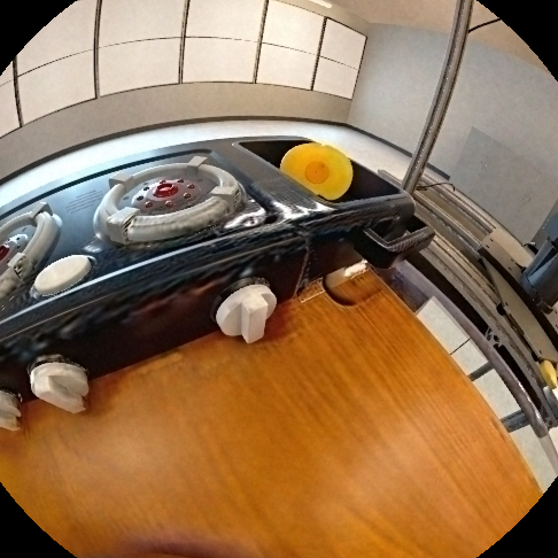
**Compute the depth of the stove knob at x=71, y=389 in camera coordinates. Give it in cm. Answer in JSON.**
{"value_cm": 6.4}

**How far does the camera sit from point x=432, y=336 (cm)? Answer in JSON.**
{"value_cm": 12.8}

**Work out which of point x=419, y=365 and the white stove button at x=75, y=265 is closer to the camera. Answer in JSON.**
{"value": "white stove button at x=75, y=265"}

